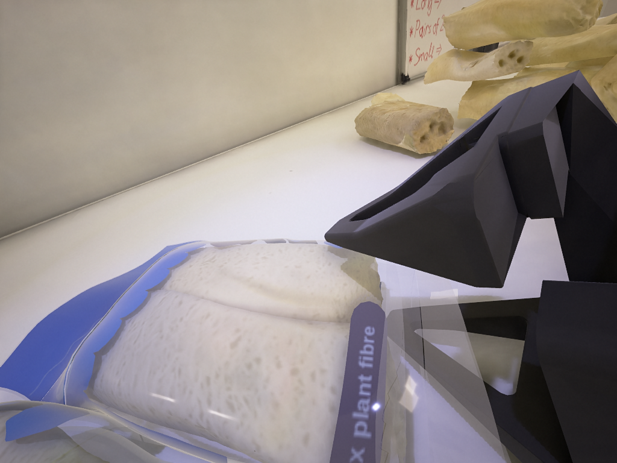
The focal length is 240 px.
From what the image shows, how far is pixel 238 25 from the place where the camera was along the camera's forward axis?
463 mm

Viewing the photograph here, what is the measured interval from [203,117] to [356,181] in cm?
36.1

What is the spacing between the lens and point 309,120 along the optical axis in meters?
0.63

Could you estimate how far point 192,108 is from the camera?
18.43 inches

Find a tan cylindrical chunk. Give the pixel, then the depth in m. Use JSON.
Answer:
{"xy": [414, 120], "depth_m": 0.316}

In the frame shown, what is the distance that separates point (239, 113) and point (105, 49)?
0.735ft

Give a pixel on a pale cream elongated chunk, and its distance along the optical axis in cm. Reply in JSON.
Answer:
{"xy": [503, 61], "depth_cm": 30.1}

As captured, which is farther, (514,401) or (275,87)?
(275,87)

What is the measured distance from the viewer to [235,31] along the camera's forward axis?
0.47 meters

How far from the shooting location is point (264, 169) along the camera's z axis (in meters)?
0.41

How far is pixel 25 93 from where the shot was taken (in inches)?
13.35

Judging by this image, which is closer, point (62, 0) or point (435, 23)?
point (62, 0)

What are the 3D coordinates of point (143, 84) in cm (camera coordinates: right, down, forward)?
(-28.0, -24.9, 41.2)

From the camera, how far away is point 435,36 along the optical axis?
79.0cm

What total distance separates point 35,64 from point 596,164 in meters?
0.57

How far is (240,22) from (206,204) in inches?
15.13

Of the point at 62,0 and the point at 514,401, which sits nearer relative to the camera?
the point at 514,401

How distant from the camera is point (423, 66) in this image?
2.642ft

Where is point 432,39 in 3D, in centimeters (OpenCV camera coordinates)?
(40.0, -62.0, 78.5)
